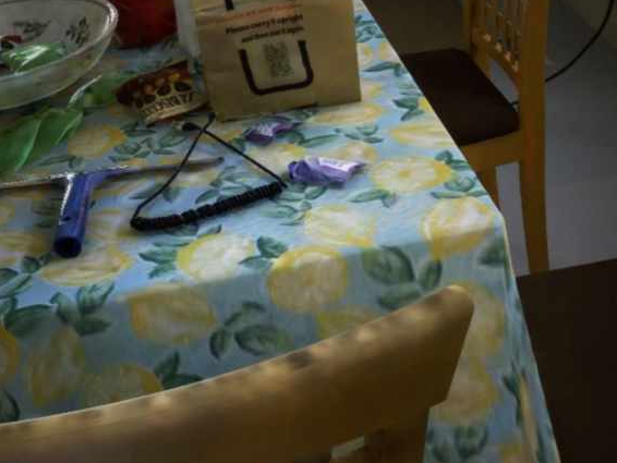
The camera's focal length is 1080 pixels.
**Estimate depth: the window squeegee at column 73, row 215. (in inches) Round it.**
I'd estimate 42 inches.

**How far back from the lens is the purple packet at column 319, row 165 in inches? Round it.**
44 inches.

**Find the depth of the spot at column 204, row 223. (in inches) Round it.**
Roughly 43 inches.

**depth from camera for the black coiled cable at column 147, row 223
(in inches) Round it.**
Looks like 42 inches.

